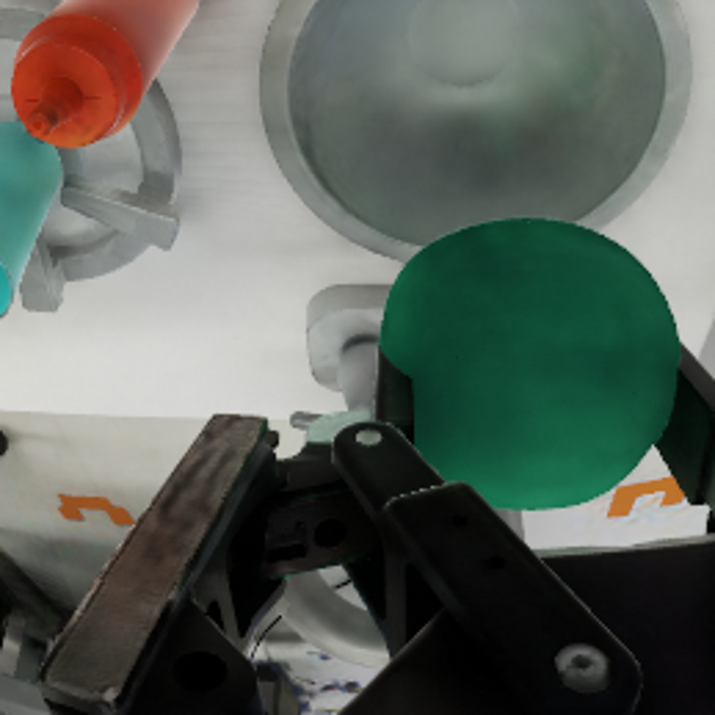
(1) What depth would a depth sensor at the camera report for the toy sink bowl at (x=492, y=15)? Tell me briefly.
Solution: That's 29.1 centimetres.
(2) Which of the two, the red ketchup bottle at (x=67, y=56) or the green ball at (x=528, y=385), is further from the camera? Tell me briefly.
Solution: The red ketchup bottle lies farther out.
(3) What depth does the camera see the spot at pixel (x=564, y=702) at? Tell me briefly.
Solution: The spot at pixel (x=564, y=702) sits about 6.5 centimetres away.
